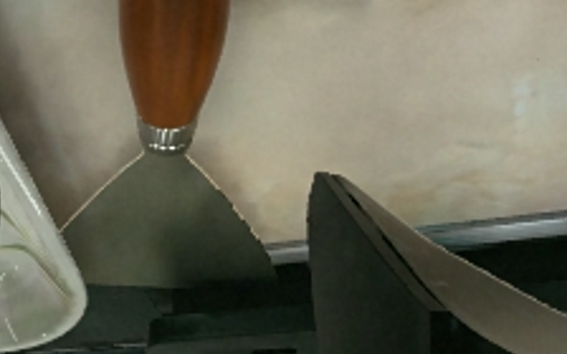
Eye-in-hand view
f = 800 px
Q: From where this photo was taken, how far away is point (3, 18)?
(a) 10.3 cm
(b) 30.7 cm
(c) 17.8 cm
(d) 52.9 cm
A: c
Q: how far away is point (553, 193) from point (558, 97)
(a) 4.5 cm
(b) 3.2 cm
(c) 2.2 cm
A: a
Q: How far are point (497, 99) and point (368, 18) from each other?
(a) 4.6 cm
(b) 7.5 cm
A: a
